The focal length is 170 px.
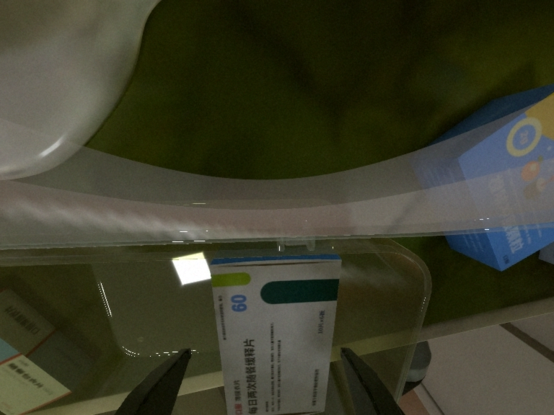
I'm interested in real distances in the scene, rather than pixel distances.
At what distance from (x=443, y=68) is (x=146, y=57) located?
0.702 feet

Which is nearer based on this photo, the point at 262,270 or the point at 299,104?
the point at 262,270

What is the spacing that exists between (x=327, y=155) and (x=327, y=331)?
124 millimetres

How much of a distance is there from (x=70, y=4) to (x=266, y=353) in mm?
231

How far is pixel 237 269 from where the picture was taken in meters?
0.086

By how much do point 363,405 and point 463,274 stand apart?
20.0 cm

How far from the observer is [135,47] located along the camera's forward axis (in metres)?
0.107

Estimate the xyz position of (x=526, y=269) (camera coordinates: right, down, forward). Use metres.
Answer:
(0.275, 0.068, 0.184)

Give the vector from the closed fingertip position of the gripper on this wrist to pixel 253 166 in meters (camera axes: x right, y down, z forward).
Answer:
(-0.012, -0.112, 0.042)

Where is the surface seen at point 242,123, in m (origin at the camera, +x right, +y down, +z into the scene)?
(-0.026, -0.064, 0.127)

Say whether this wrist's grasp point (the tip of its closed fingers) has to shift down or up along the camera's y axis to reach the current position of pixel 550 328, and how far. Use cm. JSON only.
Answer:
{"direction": "down", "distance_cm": 26.8}

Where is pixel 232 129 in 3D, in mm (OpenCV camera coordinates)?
(-34, -60, 127)

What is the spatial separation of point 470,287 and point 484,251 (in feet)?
0.287

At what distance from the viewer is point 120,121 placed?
0.121 meters

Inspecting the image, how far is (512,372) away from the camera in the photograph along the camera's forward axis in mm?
564

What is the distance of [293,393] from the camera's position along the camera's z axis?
0.114m

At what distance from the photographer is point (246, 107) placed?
0.124 metres

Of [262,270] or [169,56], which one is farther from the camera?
[169,56]

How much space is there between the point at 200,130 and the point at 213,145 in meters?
0.014

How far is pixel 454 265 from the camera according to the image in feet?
0.576

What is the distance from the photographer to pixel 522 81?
0.434 ft

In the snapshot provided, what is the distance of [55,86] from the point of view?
103 millimetres

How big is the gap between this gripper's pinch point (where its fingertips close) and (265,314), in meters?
0.018

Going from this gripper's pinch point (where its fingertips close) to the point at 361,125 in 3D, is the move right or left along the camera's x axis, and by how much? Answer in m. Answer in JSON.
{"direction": "right", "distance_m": 0.075}
